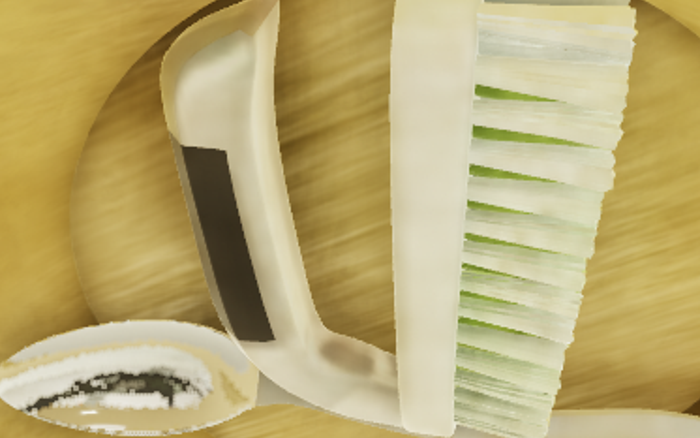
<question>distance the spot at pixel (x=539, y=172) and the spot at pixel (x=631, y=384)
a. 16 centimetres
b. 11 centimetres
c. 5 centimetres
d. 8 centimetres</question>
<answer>b</answer>
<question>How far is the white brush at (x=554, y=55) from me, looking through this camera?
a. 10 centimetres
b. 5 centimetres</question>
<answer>a</answer>
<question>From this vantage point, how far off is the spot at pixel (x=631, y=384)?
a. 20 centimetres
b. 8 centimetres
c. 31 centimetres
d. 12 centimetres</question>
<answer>a</answer>
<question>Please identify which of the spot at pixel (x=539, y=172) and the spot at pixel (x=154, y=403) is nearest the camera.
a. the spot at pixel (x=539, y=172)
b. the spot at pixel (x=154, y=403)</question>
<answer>a</answer>
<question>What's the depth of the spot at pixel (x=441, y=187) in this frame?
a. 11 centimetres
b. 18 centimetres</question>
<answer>a</answer>
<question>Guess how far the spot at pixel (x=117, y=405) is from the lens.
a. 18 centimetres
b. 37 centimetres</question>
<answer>a</answer>
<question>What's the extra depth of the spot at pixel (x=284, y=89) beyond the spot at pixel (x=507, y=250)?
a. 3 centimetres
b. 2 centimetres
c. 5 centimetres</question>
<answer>a</answer>
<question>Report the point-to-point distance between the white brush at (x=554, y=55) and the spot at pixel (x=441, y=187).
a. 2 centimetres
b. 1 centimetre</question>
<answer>a</answer>
